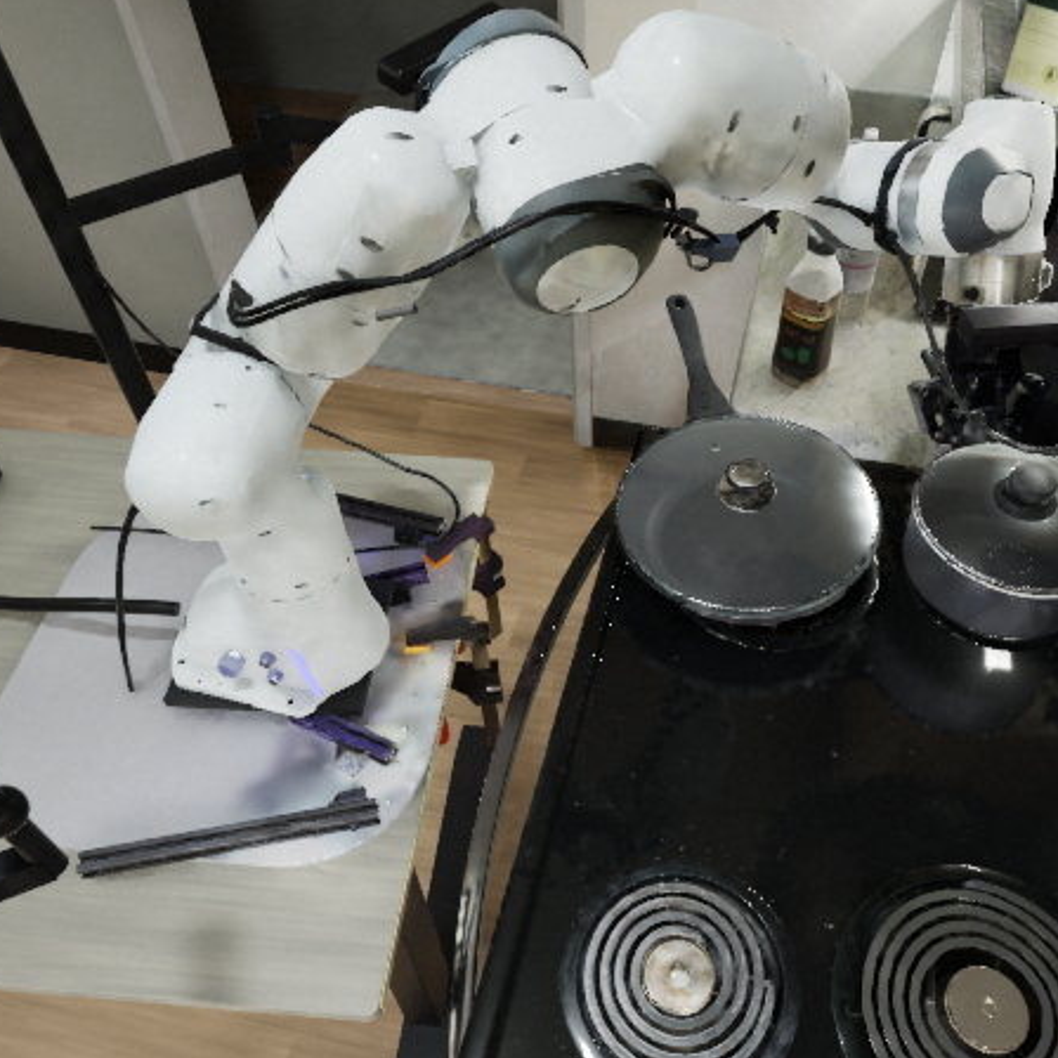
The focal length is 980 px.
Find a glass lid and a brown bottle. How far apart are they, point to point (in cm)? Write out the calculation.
Glass lid: pixel (716, 527), depth ≈ 95.5 cm
Brown bottle: pixel (801, 294), depth ≈ 120.4 cm
Gap across the image ≈ 31.9 cm
Depth gap = 120.4 - 95.5 = 24.9 cm
Straight-line distance = sqrt(gap across the image^2 + depth gap^2) = sqrt(31.9^2 + 24.9^2) = 40.5 cm
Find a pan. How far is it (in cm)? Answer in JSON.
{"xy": [704, 405], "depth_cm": 110.1}
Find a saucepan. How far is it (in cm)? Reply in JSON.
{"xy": [955, 598], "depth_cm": 90.6}
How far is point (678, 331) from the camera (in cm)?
114.4
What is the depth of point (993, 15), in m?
1.43
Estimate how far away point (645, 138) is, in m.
0.61
